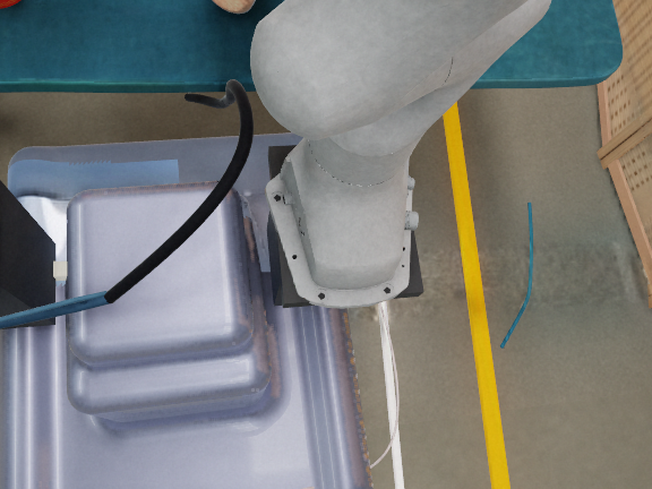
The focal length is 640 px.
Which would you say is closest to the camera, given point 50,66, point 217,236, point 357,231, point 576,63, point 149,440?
point 357,231

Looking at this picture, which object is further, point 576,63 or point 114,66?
point 576,63

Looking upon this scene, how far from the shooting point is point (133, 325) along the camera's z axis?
28.12 inches

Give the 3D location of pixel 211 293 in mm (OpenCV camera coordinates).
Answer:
(-132, 56, 737)

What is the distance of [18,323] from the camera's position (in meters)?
0.69

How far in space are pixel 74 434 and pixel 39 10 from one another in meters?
0.64

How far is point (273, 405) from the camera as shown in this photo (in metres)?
1.08

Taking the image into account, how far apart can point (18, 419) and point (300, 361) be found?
45.5 centimetres

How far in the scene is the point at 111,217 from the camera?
0.75 metres

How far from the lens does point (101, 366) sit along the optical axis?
2.460ft

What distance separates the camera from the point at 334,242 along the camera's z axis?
705 millimetres

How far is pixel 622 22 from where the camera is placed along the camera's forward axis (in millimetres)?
1709

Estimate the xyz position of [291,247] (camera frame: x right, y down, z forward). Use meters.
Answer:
(-0.041, 0.003, 0.770)

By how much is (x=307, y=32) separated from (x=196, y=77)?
0.47m

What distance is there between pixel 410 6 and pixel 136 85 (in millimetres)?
555

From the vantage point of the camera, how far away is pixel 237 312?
736 millimetres

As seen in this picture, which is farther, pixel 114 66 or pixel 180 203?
pixel 114 66

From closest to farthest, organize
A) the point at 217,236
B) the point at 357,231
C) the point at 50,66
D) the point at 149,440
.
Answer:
the point at 357,231 → the point at 217,236 → the point at 50,66 → the point at 149,440

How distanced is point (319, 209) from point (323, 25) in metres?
0.30

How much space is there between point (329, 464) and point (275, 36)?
798mm

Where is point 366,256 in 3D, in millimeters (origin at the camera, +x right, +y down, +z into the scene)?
(44, 13, 713)

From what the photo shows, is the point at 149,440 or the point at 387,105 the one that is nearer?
the point at 387,105

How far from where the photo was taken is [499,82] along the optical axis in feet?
3.02
